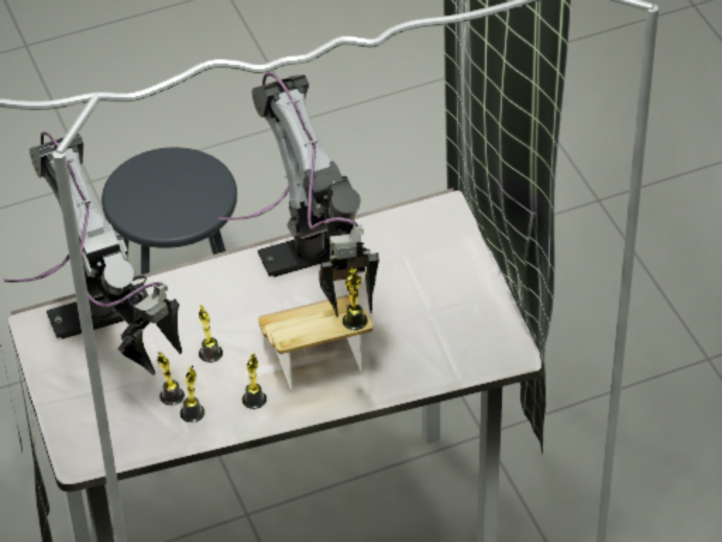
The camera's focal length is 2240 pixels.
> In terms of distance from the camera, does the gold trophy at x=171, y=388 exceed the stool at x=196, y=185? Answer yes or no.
No.
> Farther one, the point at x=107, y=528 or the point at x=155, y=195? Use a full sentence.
Ranking the point at x=107, y=528 and the point at x=155, y=195 by depth, the farther comes out as the point at x=155, y=195.
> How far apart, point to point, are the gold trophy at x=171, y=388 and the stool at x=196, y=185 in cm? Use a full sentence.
The vector from the gold trophy at x=171, y=388 to the stool at x=196, y=185 has a length of 95 cm.
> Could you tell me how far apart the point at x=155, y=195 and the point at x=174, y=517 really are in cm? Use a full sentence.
The segment joining the point at x=155, y=195 and the point at x=174, y=517 has a length of 75 cm.
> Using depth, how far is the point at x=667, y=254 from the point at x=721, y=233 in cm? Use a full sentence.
The distance from the point at x=667, y=254 to the point at x=721, y=233 is 16 cm.
